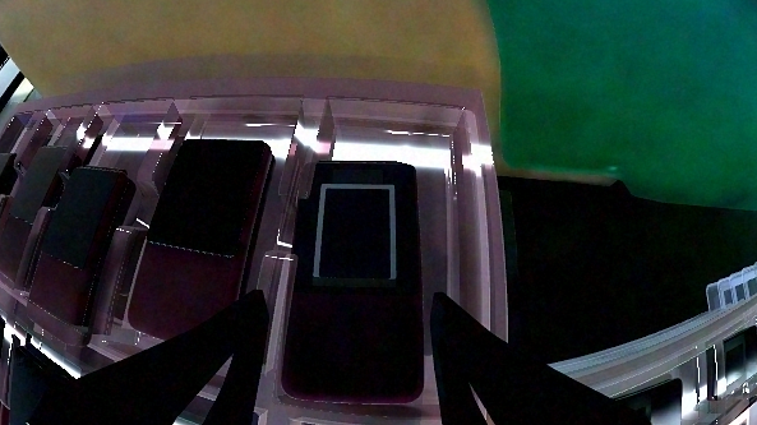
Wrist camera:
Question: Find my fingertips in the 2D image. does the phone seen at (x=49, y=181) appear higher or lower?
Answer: Higher.

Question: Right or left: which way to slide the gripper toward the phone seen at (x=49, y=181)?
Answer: left

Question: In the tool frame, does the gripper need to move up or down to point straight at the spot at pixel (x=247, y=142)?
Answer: up

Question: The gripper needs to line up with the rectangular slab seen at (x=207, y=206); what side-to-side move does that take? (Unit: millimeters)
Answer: left 66

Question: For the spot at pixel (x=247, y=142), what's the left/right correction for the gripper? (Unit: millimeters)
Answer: left 53

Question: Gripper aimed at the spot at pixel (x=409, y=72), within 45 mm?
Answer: No.

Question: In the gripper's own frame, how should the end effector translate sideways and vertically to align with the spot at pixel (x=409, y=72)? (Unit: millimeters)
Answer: right 38, up 65

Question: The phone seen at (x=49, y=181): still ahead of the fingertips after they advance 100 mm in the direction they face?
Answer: No.

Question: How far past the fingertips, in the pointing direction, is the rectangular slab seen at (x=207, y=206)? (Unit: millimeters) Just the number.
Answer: 42

